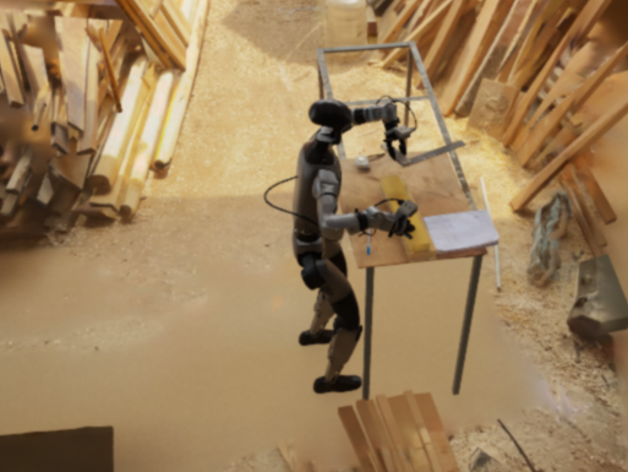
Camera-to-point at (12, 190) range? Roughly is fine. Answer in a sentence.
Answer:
The distance between the lens and the point at (12, 190) is 3.5 meters.
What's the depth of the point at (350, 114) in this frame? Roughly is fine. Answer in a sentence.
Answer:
The point at (350, 114) appears at a camera distance of 2.4 meters.
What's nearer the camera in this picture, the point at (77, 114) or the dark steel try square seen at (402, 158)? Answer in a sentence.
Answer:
Comparing the point at (77, 114) and the dark steel try square seen at (402, 158), the smaller distance from the camera belongs to the dark steel try square seen at (402, 158).
